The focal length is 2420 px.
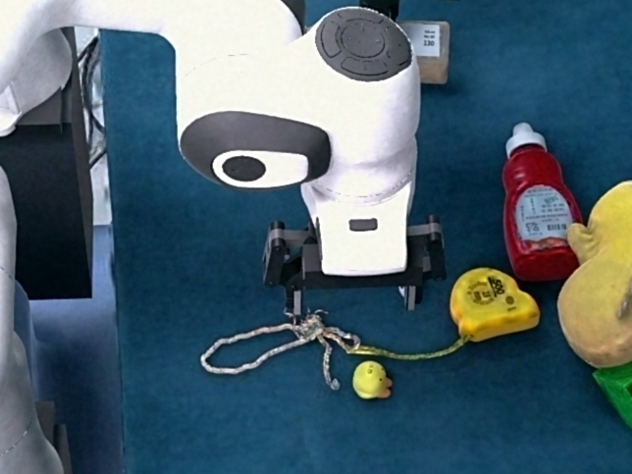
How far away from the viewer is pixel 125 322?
2.360m

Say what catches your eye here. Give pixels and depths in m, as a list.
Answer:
- small yellow toy (374, 374): 2.291 m
- knotted rope (314, 325): 2.345 m
- red ketchup bottle (536, 187): 2.397 m
- yellow tape measure (487, 304): 2.331 m
- green compartment box (629, 385): 2.265 m

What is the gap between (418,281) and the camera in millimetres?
1845

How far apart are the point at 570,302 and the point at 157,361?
15.78 inches

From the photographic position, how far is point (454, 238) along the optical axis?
2420mm

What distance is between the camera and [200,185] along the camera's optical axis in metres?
2.454

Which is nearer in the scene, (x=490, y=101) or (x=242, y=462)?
(x=242, y=462)

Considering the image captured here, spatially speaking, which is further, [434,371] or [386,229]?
[434,371]

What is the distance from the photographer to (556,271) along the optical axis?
237.6 cm

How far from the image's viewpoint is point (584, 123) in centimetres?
250.4

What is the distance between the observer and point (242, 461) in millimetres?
2273

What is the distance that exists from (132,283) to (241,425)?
0.640ft

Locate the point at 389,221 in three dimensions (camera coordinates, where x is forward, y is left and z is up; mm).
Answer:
(1816, -55, 12)

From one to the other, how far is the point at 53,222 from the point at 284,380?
0.440 meters

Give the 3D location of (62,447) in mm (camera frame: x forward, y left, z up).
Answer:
(2282, 239, -199)

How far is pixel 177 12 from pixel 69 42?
769 mm

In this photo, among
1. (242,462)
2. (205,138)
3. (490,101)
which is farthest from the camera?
(490,101)

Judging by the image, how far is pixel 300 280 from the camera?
1.952m
